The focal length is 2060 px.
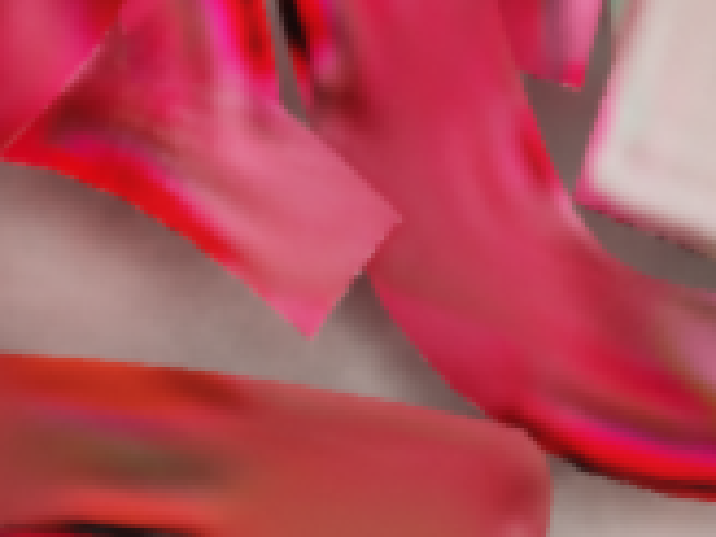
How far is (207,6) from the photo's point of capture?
0.16m

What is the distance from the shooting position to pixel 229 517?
136 millimetres

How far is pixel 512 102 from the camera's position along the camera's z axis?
15.6cm

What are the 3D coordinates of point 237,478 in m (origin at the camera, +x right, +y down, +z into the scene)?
(-0.008, 0.014, 0.137)

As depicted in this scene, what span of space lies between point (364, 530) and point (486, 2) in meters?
0.04

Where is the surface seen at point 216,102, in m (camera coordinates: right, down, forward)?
(-0.011, -0.012, 0.154)

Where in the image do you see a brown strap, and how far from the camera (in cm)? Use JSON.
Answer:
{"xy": [106, 434], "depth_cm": 13.7}

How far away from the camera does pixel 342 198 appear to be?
0.501 feet

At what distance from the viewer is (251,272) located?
14.9 centimetres

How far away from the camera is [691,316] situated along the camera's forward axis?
0.15 m

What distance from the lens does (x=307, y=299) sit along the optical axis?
0.15 meters

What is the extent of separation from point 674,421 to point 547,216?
18 millimetres

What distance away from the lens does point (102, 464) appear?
0.14m

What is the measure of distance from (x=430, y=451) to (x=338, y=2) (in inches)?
1.48
